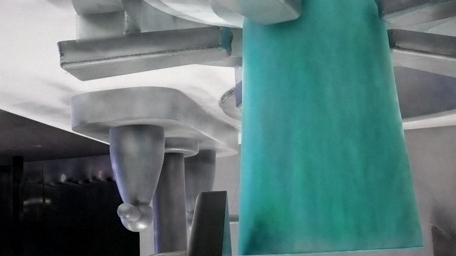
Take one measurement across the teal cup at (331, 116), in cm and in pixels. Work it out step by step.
Real span ~ 4.0 cm
Edge pixels: (241, 121), (400, 113)
Apparent span = sqrt((400 - 241)**2 + (121 - 113)**2) = 159 px
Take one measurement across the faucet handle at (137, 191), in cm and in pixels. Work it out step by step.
Real span ~ 5.4 cm
Edge pixels: (137, 124), (137, 231)
Apparent span = 231 - 124 = 107 px
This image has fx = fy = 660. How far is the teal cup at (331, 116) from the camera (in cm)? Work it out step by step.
Depth = focal length * real span / apparent span = 660 * 4.0 / 159 = 16.6 cm
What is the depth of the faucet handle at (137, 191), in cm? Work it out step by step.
Depth = focal length * real span / apparent span = 660 * 5.4 / 107 = 33.3 cm
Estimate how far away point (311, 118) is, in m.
0.157
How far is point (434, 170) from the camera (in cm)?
46.5
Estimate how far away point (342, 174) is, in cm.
15.3
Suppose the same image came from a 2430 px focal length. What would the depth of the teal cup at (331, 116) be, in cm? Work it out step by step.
Depth = focal length * real span / apparent span = 2430 * 4.0 / 159 = 61.1 cm
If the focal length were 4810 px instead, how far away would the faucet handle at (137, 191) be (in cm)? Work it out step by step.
Depth = focal length * real span / apparent span = 4810 * 5.4 / 107 = 242.7 cm
